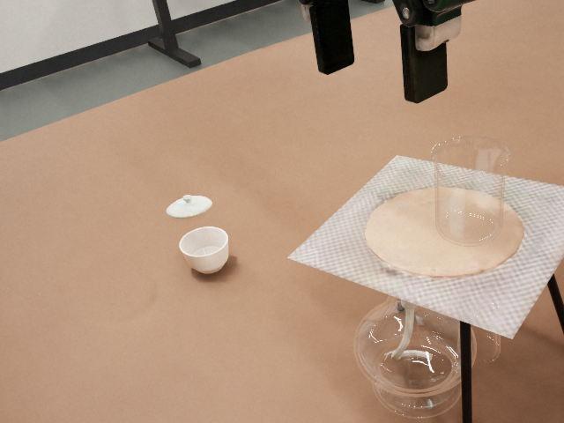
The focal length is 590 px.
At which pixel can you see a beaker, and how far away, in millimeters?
(475, 156), 314 millimeters

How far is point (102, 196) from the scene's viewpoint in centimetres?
67.0

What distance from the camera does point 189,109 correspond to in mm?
844

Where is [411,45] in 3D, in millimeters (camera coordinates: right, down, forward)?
(58, -74, 264)

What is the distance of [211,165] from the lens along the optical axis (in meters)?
0.693

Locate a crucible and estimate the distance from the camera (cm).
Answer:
(210, 247), 54.1 cm

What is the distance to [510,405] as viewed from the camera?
1.201 ft

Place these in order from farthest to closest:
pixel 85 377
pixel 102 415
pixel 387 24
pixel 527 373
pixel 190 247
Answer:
pixel 387 24 → pixel 190 247 → pixel 85 377 → pixel 102 415 → pixel 527 373

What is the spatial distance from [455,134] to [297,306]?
0.310 m

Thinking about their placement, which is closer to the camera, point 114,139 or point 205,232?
point 205,232

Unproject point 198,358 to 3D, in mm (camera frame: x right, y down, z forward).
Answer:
(-62, 109, 440)

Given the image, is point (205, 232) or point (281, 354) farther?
point (205, 232)

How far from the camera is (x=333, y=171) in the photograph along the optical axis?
637 millimetres

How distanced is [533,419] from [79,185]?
545mm

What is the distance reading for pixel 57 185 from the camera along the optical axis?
0.712 meters

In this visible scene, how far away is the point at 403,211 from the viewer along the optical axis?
347 millimetres

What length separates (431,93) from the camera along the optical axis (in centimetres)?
28.3

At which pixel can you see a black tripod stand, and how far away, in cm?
(465, 383), 31.7 cm

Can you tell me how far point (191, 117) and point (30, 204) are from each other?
0.247 metres

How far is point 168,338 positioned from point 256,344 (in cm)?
7.2
